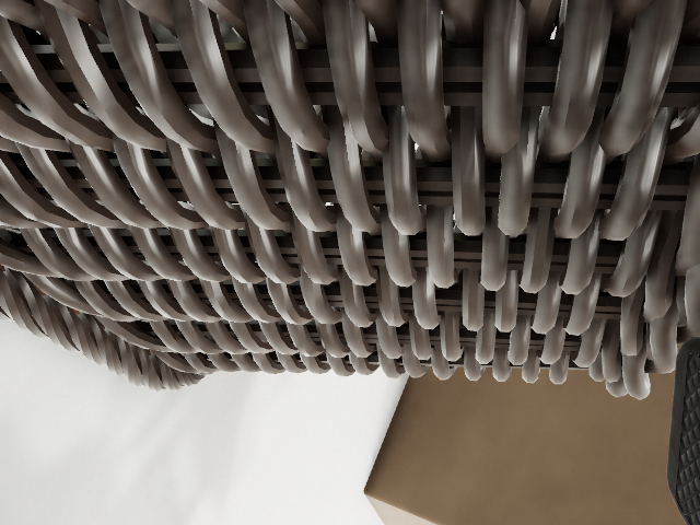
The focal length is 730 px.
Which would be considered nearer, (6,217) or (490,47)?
(490,47)

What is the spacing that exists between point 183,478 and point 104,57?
0.604 ft

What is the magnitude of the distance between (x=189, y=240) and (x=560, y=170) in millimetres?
49

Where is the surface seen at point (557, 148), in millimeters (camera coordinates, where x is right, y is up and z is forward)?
(18, 10, 65)

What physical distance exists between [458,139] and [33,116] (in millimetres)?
42

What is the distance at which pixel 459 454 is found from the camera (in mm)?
519

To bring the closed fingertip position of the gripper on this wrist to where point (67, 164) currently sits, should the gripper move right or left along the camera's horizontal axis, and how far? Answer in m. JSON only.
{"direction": "left", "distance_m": 0.025}

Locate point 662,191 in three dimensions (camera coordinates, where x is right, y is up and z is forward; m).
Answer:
(0.031, 0.007, 0.074)

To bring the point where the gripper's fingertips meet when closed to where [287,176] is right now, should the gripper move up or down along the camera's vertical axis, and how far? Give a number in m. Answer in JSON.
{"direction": "up", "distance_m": 0.029}

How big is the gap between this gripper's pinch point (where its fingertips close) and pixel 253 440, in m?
0.188

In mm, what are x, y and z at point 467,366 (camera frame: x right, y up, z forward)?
(23, -21, 146)

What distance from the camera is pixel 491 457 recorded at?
1.691 ft

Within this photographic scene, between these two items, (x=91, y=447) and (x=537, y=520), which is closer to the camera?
(x=91, y=447)

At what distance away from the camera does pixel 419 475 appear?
0.516 meters

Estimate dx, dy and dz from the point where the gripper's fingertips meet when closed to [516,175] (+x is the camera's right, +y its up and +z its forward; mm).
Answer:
(24, 29, -22)

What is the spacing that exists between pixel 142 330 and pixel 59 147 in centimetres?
7.8

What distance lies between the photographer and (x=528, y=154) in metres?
0.070

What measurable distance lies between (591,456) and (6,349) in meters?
0.454

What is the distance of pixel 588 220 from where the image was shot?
76 mm

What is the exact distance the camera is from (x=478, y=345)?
128 mm

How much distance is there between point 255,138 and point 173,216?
2.2cm

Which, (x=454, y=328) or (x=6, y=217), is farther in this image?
(x=454, y=328)

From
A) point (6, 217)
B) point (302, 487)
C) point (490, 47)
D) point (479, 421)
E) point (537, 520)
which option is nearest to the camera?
point (490, 47)

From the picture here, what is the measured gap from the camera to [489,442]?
520 mm

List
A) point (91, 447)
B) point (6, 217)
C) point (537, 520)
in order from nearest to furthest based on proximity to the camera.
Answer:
point (6, 217)
point (91, 447)
point (537, 520)

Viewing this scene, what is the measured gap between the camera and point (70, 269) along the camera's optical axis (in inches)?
4.41

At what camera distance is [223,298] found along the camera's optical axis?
0.392 feet
